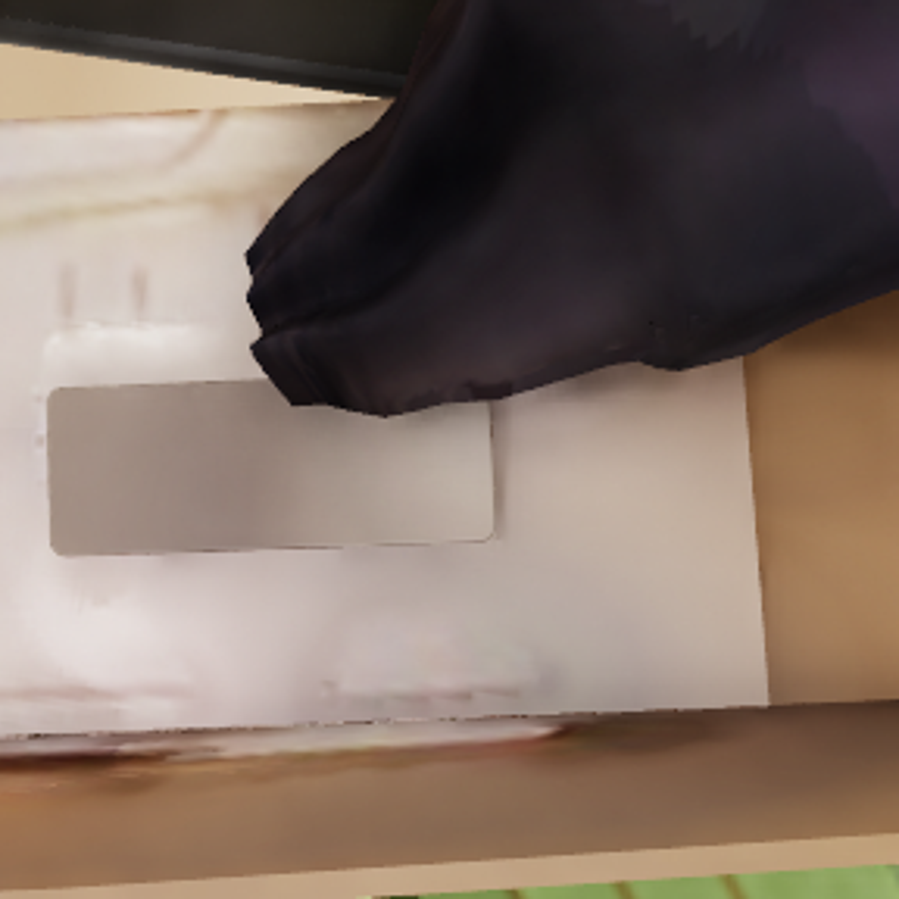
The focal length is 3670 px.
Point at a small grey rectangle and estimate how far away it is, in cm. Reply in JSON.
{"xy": [110, 476], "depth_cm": 44.4}
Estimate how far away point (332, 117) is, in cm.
44.3
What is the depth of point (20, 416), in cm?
45.0
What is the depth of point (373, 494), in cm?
44.0
